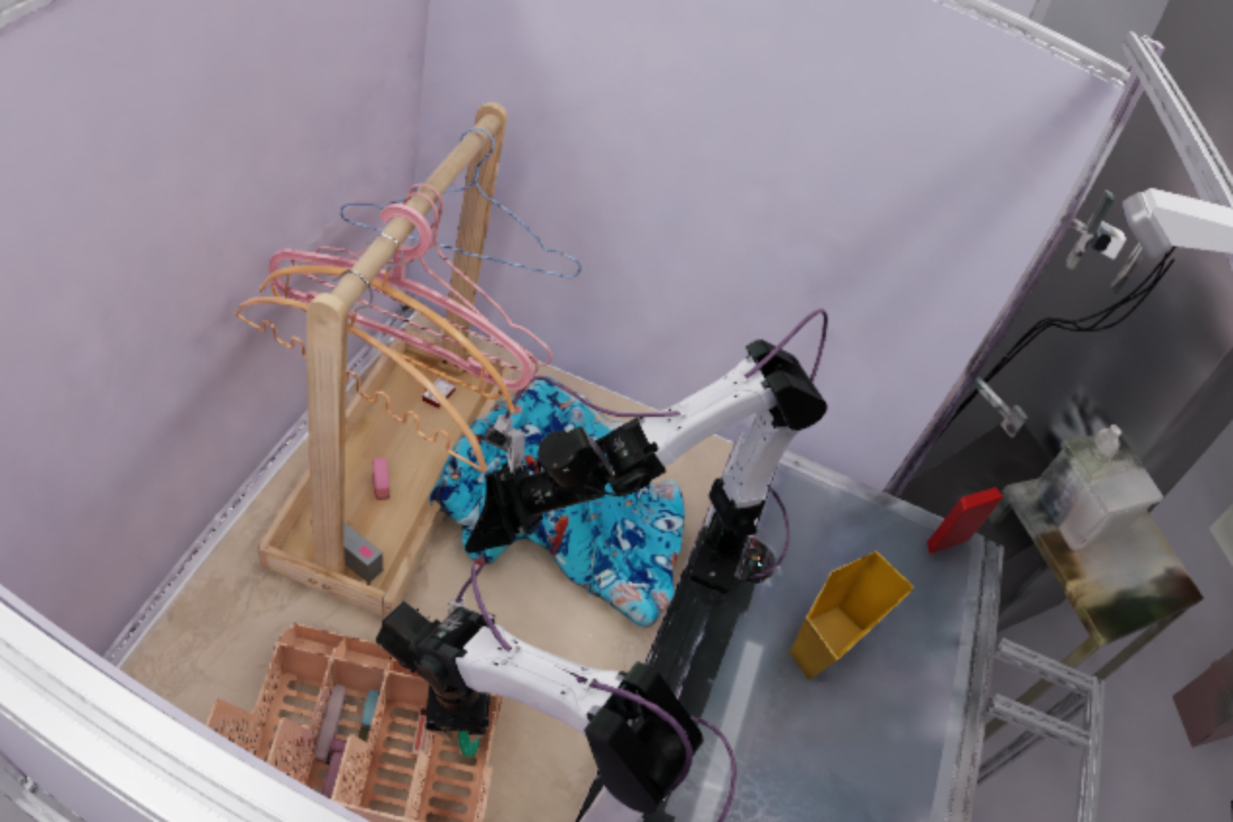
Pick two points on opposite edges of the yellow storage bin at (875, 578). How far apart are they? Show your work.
Physical span ≈ 22.6 cm
Edge pixels: (793, 659), (889, 562)
Span in the image = sqrt((889 - 793)^2 + (659 - 562)^2) = 136 px
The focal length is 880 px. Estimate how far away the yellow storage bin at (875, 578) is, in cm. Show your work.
Distance = focal length * physical span / span in the image = 880 * 22.6 / 136 = 146.2 cm
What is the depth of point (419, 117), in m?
1.501
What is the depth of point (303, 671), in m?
1.217
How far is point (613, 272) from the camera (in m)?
1.576
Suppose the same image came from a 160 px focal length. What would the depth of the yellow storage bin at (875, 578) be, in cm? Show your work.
Distance = focal length * physical span / span in the image = 160 * 22.6 / 136 = 26.6 cm
